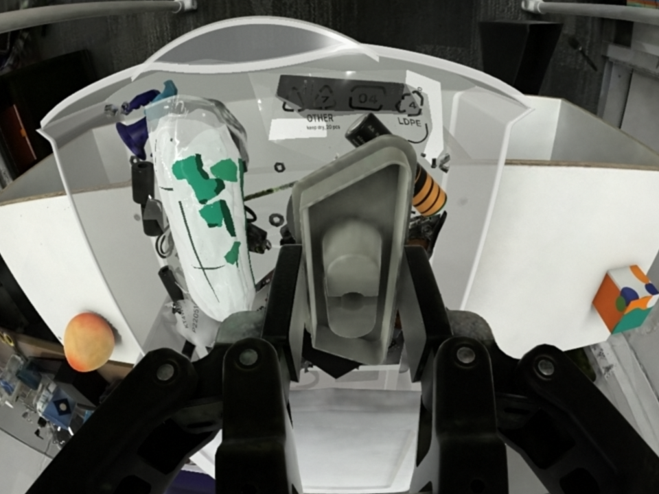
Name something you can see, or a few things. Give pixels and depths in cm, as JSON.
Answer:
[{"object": "peach", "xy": [90, 342], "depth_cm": 35.3}, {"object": "white elongated packet", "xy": [200, 237], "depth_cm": 11.6}, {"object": "multicoloured cube", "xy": [620, 309], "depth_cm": 28.6}]

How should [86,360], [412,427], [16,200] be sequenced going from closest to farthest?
[412,427], [16,200], [86,360]

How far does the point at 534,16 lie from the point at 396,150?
1.179m

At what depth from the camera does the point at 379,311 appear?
0.129 m

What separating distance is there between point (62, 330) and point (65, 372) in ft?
0.979

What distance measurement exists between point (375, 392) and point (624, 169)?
31.4 centimetres

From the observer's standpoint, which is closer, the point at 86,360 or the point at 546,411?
the point at 546,411

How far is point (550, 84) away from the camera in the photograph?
906 millimetres

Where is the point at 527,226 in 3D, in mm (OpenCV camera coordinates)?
(186, -18, 282)

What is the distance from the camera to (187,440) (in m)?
0.072

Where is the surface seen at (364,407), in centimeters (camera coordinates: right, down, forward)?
(1.5, 7.1, 13.9)

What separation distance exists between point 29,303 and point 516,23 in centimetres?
187.4

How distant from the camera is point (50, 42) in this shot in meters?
0.829

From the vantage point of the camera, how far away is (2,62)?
2.470 feet

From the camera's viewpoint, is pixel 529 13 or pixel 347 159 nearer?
pixel 347 159

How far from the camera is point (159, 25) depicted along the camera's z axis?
848mm

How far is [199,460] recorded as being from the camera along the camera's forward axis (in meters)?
0.215

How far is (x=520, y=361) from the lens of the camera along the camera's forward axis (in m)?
0.065
